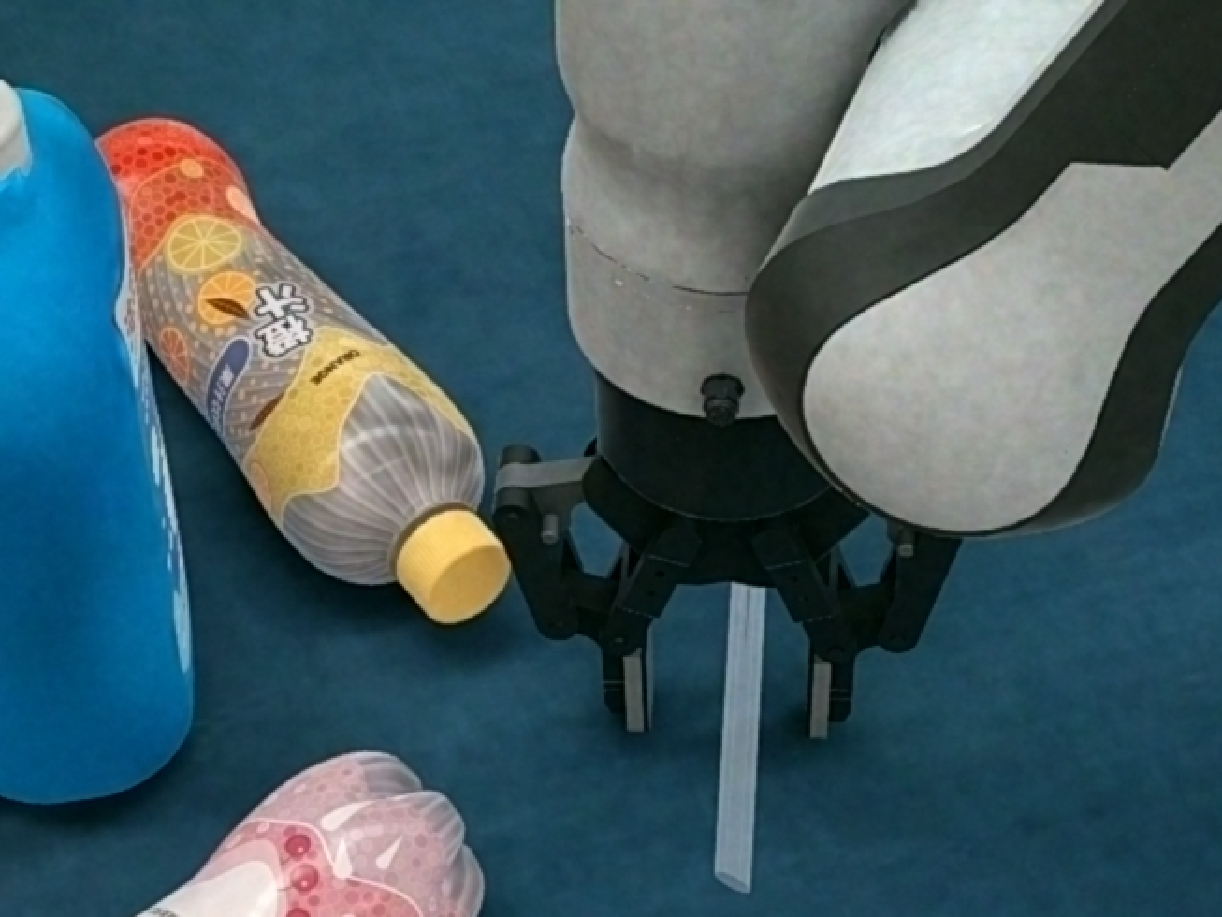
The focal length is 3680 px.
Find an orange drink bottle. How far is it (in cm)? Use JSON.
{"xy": [332, 435], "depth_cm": 112.7}
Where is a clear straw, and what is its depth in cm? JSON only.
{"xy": [740, 863], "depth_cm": 108.6}
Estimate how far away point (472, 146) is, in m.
1.307
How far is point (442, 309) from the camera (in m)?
1.254
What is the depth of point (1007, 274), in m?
0.796
